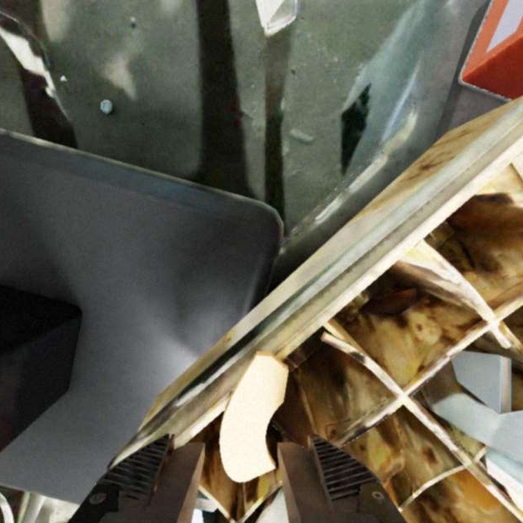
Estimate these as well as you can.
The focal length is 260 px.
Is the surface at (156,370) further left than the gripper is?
Yes

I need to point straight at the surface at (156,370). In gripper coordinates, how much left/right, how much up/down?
13.1 centimetres to the left / 2.1 centimetres down

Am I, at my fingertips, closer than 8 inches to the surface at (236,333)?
Yes

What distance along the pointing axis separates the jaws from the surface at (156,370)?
23.8 centimetres

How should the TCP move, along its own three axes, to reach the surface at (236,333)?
0.6 centimetres to the left / 5.3 centimetres up / 9.5 centimetres forward

